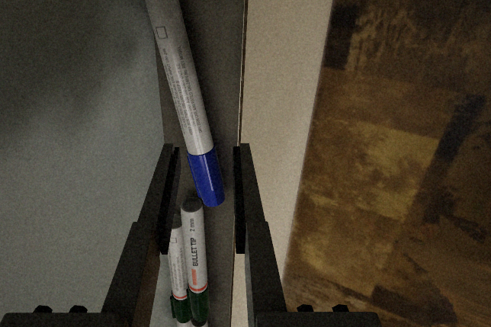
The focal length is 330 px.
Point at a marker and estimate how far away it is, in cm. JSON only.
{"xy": [162, 7], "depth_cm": 16.2}
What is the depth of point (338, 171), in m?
1.154
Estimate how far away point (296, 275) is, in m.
1.522
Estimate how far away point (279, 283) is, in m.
0.087
